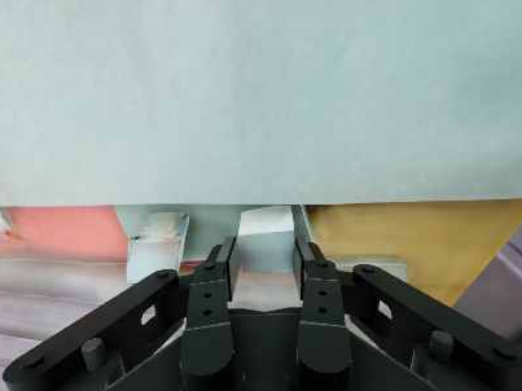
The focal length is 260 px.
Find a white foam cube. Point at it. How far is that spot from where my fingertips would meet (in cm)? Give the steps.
Where the fingertips would meet: at (265, 255), depth: about 15.4 cm
White foam cube: at (276, 236), depth: about 14.0 cm
Ahead = object depth - fingertip depth = 14.0 - 15.4 = -1.4 cm
Right of the fingertips: about 0.6 cm
Down from the fingertips: about -1.1 cm
Distance = sqrt(ahead^2 + right^2 + down^2) = sqrt((-1.4)^2 + 0.6^2 + (-1.1)^2) = 1.9 cm
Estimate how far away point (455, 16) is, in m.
0.097
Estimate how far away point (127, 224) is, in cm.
16.5
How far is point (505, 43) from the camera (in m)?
0.103
